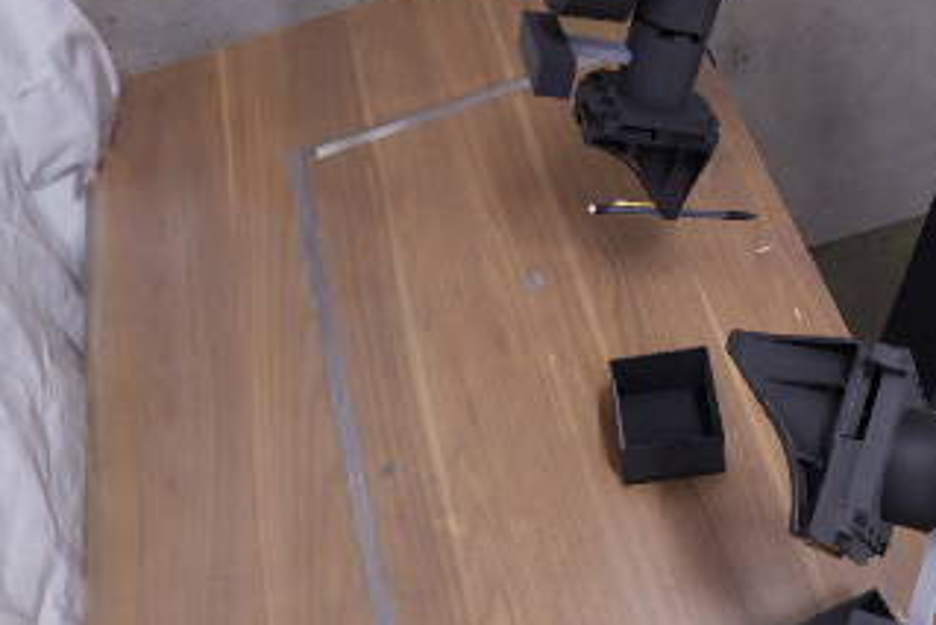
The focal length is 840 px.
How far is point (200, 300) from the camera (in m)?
0.90
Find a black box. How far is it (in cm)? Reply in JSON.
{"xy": [646, 424], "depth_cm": 74.8}
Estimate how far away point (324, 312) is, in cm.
86.6
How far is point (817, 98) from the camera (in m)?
1.44
